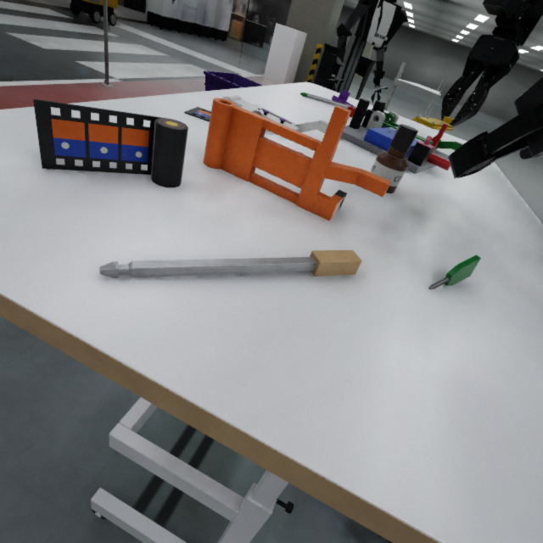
Checking: how far is the yellow angular block at 417,119 from the film at 161,164 (m)? Reply in plain English.

As the crow flies, the yellow angular block at 417,119 to the film at 161,164 is 0.659 m.

What's the distance to the yellow angular block at 417,119 from the camera position (m)? Reply in plain English.

The depth of the yellow angular block at 417,119 is 0.728 m.

distance from camera to the long grey rod at 316,263 (m)? Reply in plain English.

In camera coordinates, the long grey rod at 316,263 has a depth of 0.232 m.

Which is further off, point 140,262 or point 48,148? Reply in plain English.

Of point 140,262 and point 48,148, the more distant from the viewpoint is point 48,148.

Check: point 146,327 nearer than 0.3 m to camera?

Yep

How far back from the lens is the film at 161,164 (m)? Reply in plain English.

The picture puts the film at 161,164 at a depth of 0.267 m.

If I drew a straight line from the long grey rod at 316,263 to point 344,493, how long would it be (m)? Reply in plain English.

The long grey rod at 316,263 and point 344,493 sit about 0.136 m from each other.

